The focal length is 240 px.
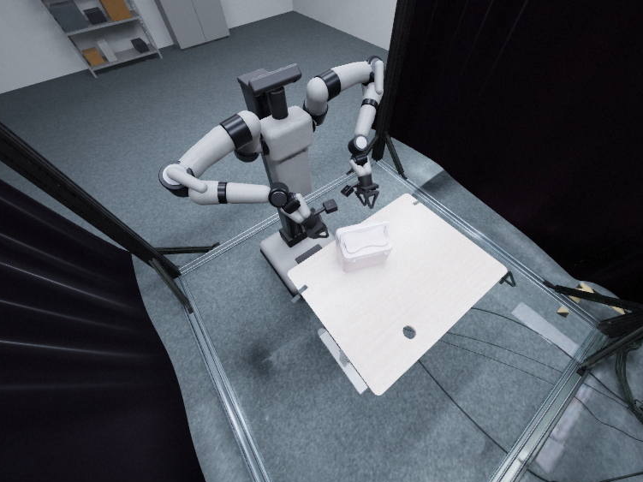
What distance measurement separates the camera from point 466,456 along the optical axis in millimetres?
1210

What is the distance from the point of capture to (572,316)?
60.95 inches

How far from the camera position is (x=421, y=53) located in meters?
1.975

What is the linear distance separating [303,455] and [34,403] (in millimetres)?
1105

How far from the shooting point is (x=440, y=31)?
70.76 inches

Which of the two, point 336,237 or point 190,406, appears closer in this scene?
point 336,237

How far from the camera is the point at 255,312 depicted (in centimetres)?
163.6

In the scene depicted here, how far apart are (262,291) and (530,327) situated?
1.755 m

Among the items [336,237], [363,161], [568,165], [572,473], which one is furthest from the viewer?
[568,165]

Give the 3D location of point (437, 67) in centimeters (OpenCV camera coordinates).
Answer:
(95.2, -142.3, 196.7)

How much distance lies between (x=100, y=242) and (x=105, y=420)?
1214 millimetres

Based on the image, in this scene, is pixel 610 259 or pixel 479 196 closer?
pixel 610 259

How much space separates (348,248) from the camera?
3.212 ft

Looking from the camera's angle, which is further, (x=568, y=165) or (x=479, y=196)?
(x=479, y=196)

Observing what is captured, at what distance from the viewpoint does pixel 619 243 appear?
142.5cm

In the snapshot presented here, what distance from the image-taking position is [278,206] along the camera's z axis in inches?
28.77

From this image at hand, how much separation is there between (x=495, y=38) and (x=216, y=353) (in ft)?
8.983

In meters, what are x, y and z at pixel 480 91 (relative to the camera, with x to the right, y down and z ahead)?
(1.196, -1.127, 1.808)

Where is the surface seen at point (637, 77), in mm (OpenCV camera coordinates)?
(1550, -803, 1182)

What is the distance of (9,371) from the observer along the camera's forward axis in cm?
76.3

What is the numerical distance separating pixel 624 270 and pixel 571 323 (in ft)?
1.508

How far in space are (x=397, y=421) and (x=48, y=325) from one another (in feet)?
5.480

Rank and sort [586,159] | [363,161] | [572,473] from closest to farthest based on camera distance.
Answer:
1. [363,161]
2. [572,473]
3. [586,159]
